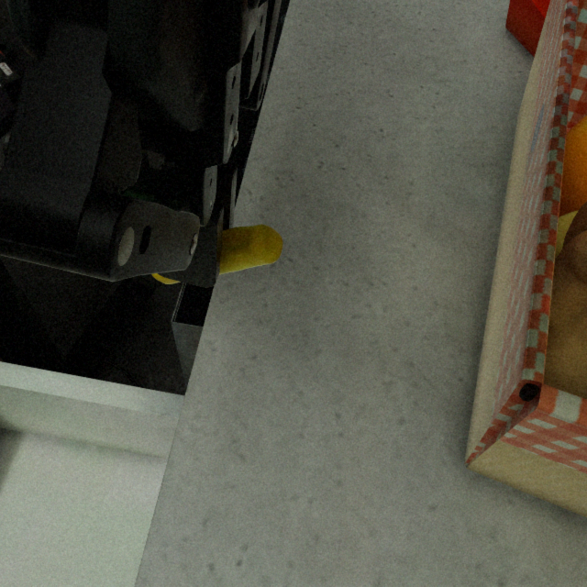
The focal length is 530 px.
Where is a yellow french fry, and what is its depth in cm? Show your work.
Pixel: (241, 252)
Opposite edges: (244, 226), (252, 266)
Size in the image = sqrt((252 - 244)^2 + (266 - 226)^2) = 41 px
Real size ≈ 1.3 cm
Distance = focal length * real size / size in the image = 530 * 1.3 / 41 = 16.8 cm
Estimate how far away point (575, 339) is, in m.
0.148
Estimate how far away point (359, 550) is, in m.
0.187
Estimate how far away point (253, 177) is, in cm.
28.0
